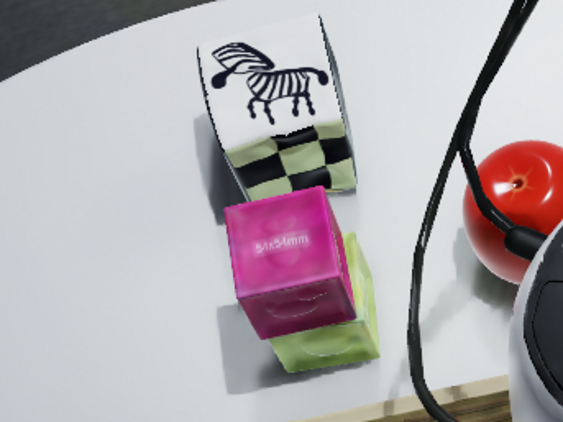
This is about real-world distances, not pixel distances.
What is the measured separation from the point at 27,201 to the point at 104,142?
61 mm

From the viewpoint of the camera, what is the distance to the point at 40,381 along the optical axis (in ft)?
2.656

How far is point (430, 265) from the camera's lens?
2.588 feet

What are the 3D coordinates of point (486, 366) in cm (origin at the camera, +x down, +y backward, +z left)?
(8.5, -75.1, -11.2)

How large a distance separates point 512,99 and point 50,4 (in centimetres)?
123.8

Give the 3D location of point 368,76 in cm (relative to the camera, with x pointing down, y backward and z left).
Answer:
(-8.4, -86.2, -5.5)

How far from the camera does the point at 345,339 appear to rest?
2.446 feet

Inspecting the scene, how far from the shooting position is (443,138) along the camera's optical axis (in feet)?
2.715

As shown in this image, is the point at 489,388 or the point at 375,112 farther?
the point at 375,112

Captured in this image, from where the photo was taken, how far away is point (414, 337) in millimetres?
566

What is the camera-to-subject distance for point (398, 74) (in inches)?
33.76

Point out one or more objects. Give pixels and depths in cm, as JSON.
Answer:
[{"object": "light green cube", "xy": [355, 344], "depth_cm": 75.5}, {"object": "pink cube", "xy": [294, 286], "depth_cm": 68.2}]

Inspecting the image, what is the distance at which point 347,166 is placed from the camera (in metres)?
0.799

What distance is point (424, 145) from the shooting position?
2.718 feet

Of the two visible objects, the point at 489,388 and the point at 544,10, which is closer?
the point at 489,388

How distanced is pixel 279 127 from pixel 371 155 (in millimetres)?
91

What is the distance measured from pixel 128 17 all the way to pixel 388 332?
3.992 ft
